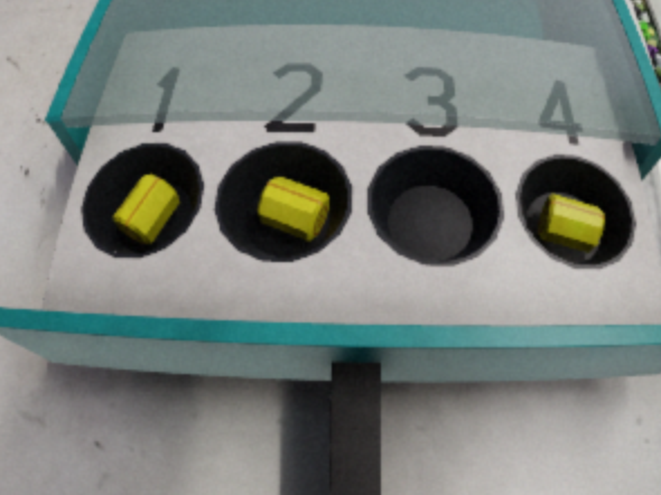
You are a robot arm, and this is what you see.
What gripper opening do I need for the small yellow cylinder at (301, 213)? A rough figure will do. Around 0.01 meters.
depth from camera for the small yellow cylinder at (301, 213)
A rough figure will do. Around 0.11 meters.
So how far is the small yellow cylinder at (301, 213) from the teal box at (451, 144)? A rough figure will do. Around 0.04 meters.
